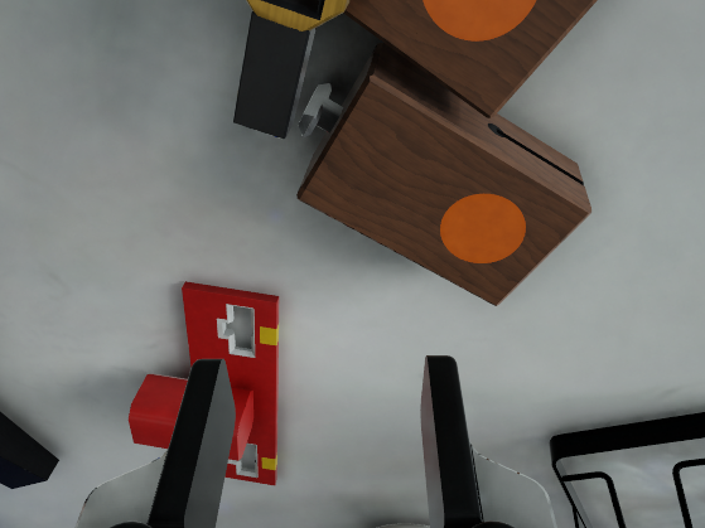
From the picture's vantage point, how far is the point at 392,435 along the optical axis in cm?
32.9

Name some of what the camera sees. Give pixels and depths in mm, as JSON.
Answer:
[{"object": "block", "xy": [483, 192], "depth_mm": 194}, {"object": "short bar", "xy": [255, 425], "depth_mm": 331}]

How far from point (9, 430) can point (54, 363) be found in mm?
66

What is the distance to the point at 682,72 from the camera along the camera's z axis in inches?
7.68

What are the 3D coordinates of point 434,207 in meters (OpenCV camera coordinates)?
(0.027, -0.019, 0.200)

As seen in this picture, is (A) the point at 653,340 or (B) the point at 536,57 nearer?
(B) the point at 536,57

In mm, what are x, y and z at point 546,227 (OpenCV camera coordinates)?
(64, -12, 199)

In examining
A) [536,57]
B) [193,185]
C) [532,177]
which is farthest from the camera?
[193,185]

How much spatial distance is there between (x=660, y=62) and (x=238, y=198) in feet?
0.52

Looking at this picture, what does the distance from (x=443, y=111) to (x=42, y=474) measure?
33.1cm

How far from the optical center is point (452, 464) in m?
0.11

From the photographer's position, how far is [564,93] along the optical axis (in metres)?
0.20

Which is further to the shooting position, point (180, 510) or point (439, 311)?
point (439, 311)

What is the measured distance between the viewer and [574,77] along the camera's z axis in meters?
0.20

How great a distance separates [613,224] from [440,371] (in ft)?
0.47

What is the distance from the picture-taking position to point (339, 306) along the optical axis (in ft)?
0.91

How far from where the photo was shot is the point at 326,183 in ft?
0.66

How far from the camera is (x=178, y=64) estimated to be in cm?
21.8
